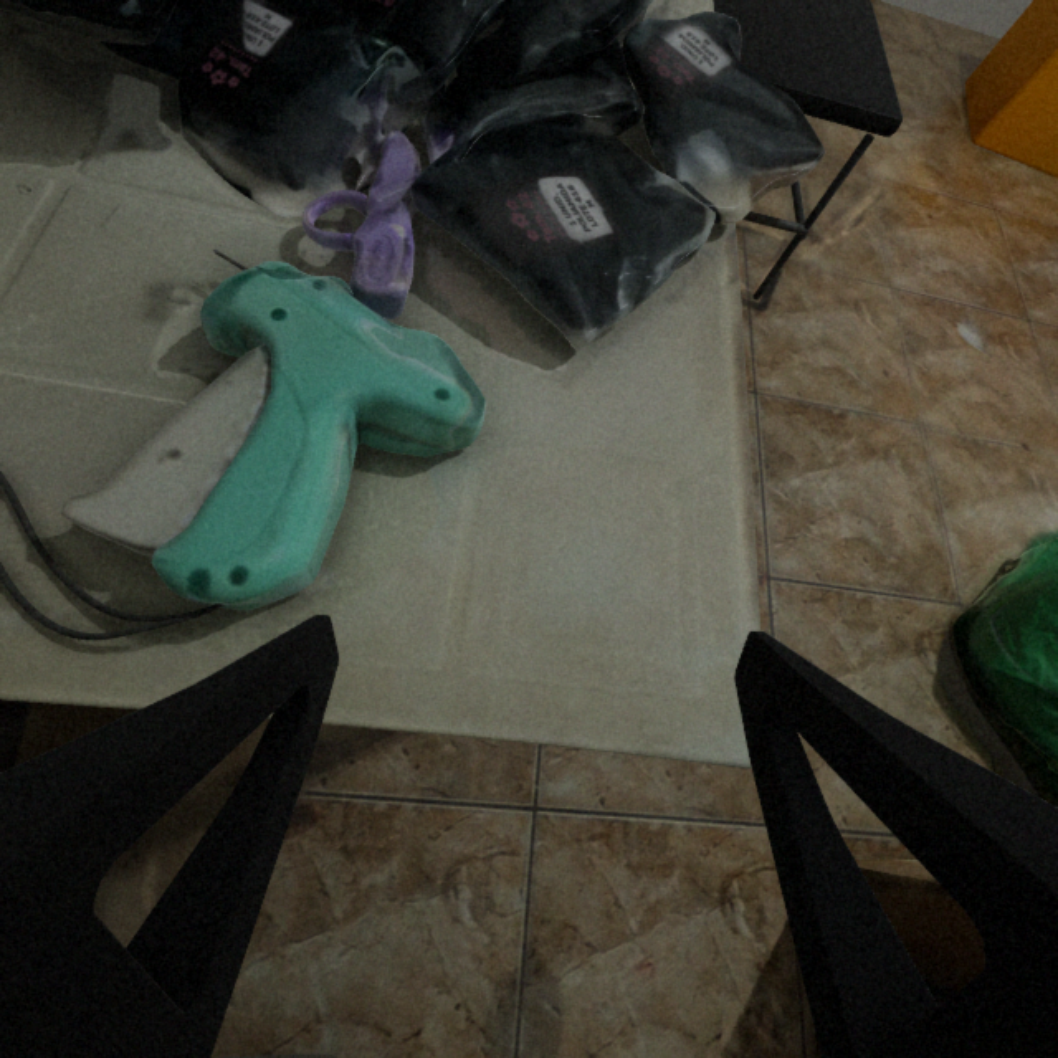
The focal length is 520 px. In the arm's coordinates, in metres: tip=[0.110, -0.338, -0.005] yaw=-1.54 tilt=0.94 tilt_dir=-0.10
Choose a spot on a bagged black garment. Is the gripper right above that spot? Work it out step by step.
Bagged black garment: at (572, 205)
Going straight down, the gripper lands at: (488, 679)
Gap right in the image ≈ 0.019 m
Gap up in the image ≈ 0.227 m
Image right, in the arm's axes = (cos(yaw), sin(yaw)) = (cos(-1.54), sin(-1.54)) = (0.031, -1.000)
Image up, in the arm's axes = (-sin(yaw), cos(yaw)) = (1.000, 0.031)
Move = gap right × image right + gap up × image up = 0.019 × (0.031, -1.000) + 0.227 × (1.000, 0.031) = (0.228, -0.012) m
New position = tip + move = (0.110, -0.338) + (0.228, -0.012) = (0.338, -0.350) m
Distance to move = √(0.228² + (-0.012)²) = 0.228 m
Lined up (within 0.02 m)? 0.228 ≥ 0.02, so no
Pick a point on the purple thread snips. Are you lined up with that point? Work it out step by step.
Purple thread snips: at (372, 283)
Going straight down, the gripper lands at: (488, 679)
Gap right in the image ≈ -0.067 m
Gap up in the image ≈ 0.159 m
Image right, in the arm's axes = (cos(yaw), sin(yaw)) = (cos(-1.54), sin(-1.54)) = (0.031, -1.000)
Image up, in the arm's axes = (-sin(yaw), cos(yaw)) = (1.000, 0.031)
Move = gap right × image right + gap up × image up = -0.067 × (0.031, -1.000) + 0.159 × (1.000, 0.031) = (0.157, 0.072) m
New position = tip + move = (0.110, -0.338) + (0.157, 0.072) = (0.267, -0.266) m
Distance to move = √(0.157² + 0.072²) = 0.173 m
Lined up (within 0.02 m)? 0.173 ≥ 0.02, so no
